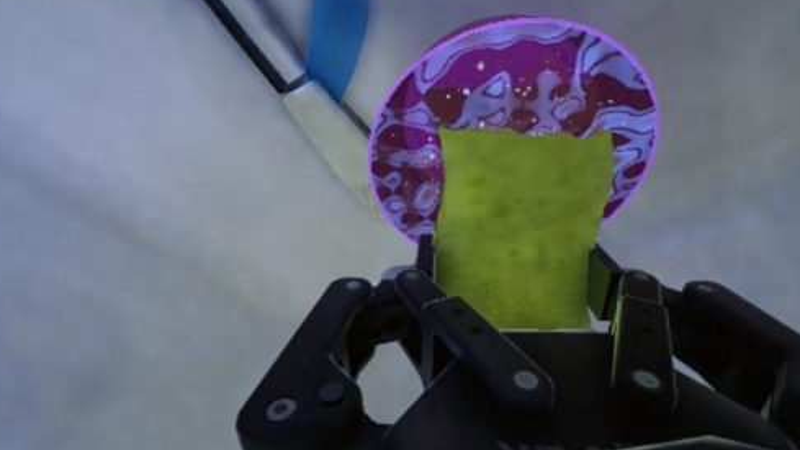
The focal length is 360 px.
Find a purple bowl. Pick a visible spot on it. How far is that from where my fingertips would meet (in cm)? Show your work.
Where the fingertips would meet: at (501, 248), depth ≈ 17.4 cm
Purple bowl: at (589, 97), depth ≈ 13.4 cm
Forward = object depth - fingertip depth = 13.4 - 17.4 = -4.0 cm
Right of the fingertips ≈ 2.7 cm
Down from the fingertips ≈ -5.6 cm
Straight-line distance = √(forward² + right² + down²) = √((-4.0)² + 2.7² + (-5.6)²) = 7.4 cm
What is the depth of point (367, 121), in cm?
19.1
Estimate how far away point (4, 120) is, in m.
0.180
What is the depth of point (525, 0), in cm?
15.2
